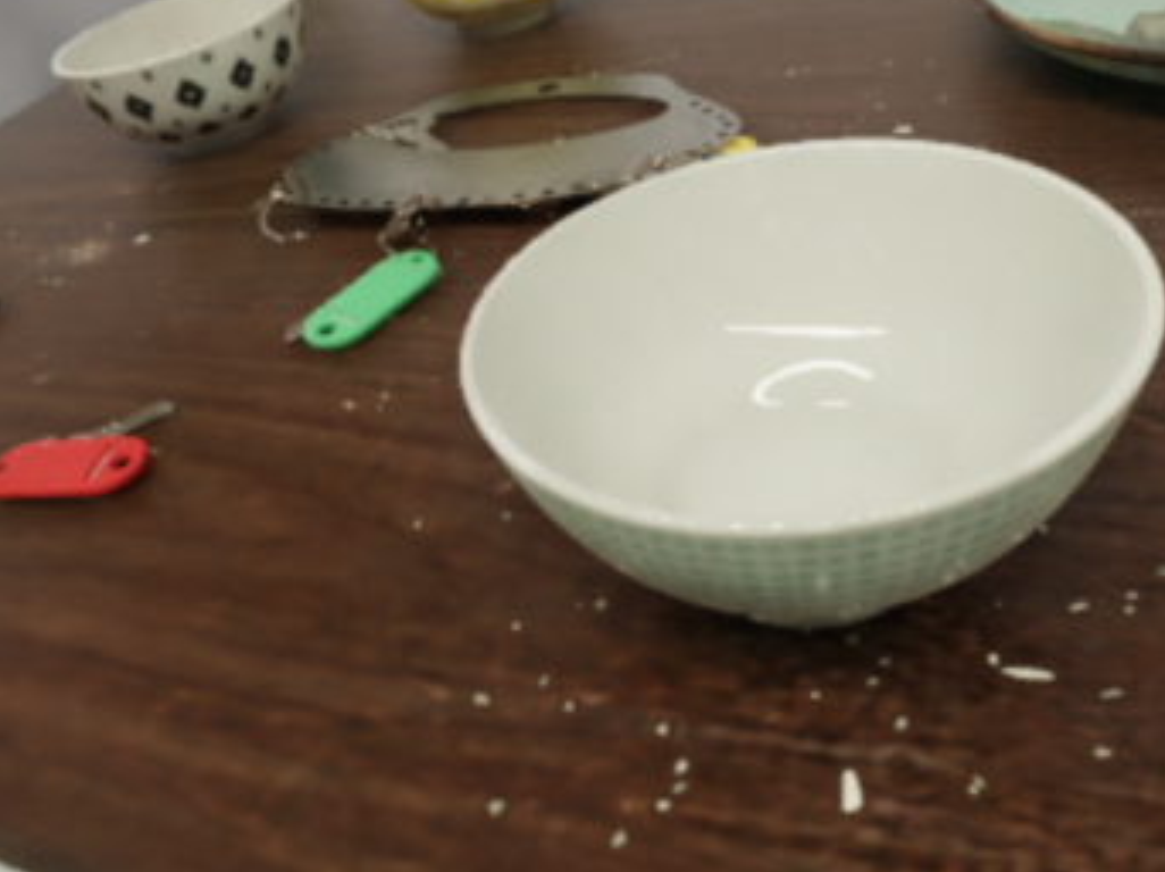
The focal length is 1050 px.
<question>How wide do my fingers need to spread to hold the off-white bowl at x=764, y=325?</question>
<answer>10.3 cm</answer>
